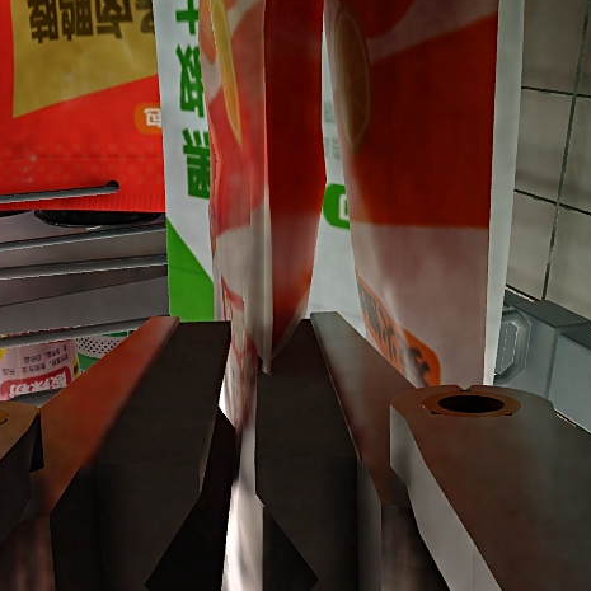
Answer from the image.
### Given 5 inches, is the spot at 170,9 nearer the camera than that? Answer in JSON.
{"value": false}

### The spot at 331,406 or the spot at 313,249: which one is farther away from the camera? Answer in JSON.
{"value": "spot at 313,249"}

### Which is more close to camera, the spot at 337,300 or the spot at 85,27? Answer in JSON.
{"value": "spot at 337,300"}

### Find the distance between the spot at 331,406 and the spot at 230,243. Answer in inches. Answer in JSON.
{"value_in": 2.3}

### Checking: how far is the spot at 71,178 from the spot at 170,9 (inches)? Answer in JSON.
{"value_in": 10.4}

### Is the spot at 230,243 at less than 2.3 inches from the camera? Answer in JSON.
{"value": false}

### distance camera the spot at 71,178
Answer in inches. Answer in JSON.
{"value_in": 20.9}

